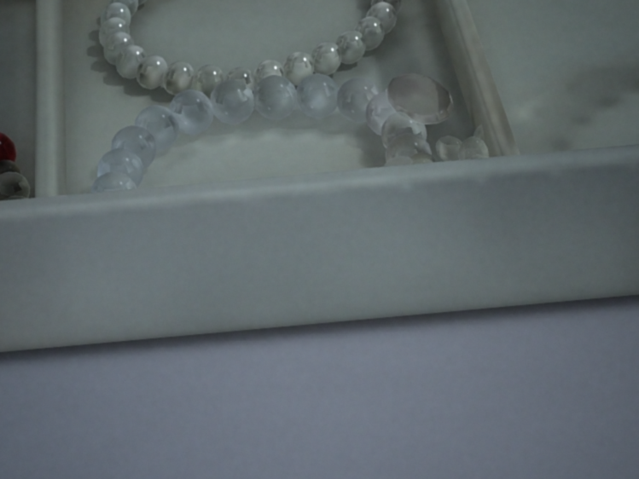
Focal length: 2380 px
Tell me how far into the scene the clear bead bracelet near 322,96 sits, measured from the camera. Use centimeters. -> 43.1
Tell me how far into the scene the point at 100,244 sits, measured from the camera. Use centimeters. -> 37.7
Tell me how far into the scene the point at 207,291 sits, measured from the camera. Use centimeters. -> 38.3
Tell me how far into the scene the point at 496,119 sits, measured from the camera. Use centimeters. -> 39.7
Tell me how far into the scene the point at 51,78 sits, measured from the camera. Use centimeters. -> 41.9
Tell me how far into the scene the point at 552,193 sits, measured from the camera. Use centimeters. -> 37.9
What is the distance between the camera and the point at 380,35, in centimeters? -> 45.4
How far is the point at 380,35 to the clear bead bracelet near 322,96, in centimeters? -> 2.9
